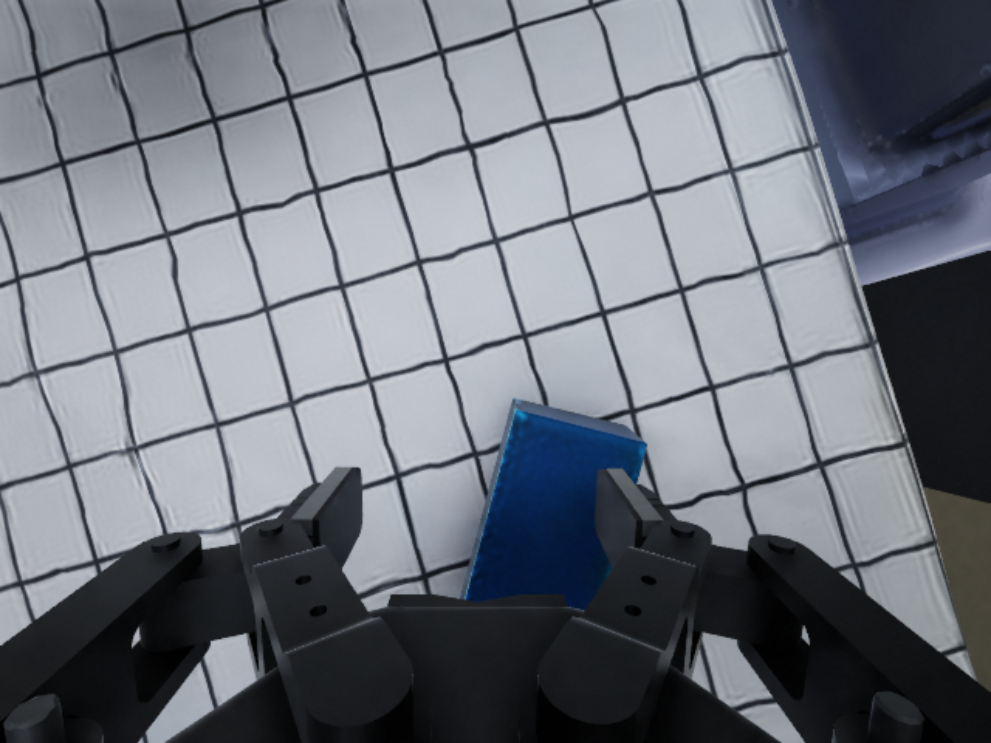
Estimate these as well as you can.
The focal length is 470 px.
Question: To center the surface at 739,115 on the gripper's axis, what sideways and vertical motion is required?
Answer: Right by 12.1 cm, up by 14.5 cm

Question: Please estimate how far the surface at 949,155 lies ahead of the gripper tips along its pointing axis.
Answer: 20.8 cm

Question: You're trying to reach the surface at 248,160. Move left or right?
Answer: Left

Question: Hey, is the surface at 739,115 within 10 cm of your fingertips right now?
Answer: Nope

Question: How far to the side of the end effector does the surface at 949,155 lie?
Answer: Right by 33.4 cm

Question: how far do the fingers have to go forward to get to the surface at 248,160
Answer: 10.2 cm

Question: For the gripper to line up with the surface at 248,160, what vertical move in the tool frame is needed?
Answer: Up by 12.6 cm

